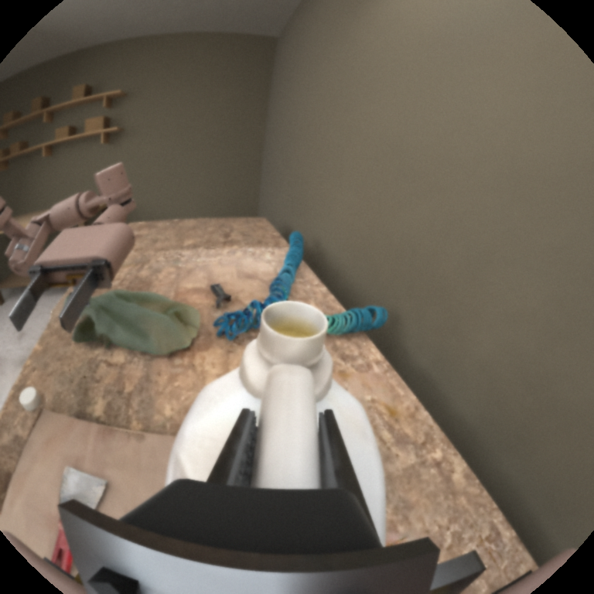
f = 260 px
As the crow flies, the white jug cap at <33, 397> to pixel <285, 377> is 54.1 cm.
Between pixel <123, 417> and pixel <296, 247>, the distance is 83.4 cm.
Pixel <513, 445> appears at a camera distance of 30.4 cm.
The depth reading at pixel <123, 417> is 34.2 cm.
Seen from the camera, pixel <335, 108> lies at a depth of 90.6 cm.
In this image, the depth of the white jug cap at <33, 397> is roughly 28.3 cm.
